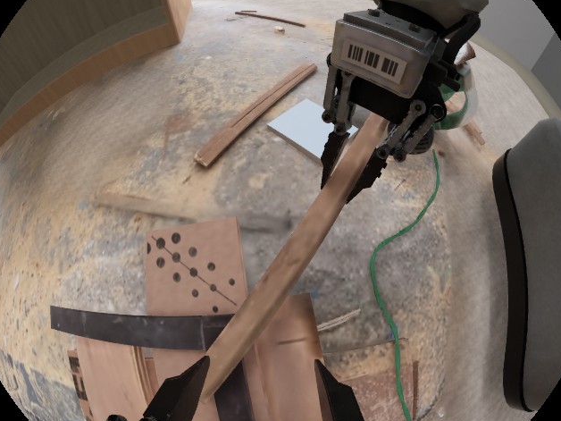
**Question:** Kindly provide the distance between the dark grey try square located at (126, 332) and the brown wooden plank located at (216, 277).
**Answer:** Just about 13.1 centimetres.

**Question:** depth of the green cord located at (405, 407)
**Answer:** I'd estimate 19.5 centimetres.

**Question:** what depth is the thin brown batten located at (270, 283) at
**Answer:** Somewhere near 17.1 centimetres.

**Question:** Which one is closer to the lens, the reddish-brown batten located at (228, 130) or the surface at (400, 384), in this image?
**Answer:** It looks like the surface at (400, 384) is nearer.

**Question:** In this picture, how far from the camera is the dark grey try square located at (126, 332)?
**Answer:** Estimated at 18.6 centimetres.

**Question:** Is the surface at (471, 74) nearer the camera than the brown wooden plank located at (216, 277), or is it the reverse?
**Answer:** Should be the brown wooden plank located at (216, 277).

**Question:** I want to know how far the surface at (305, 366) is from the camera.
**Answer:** It's roughly 20.7 centimetres from the lens.

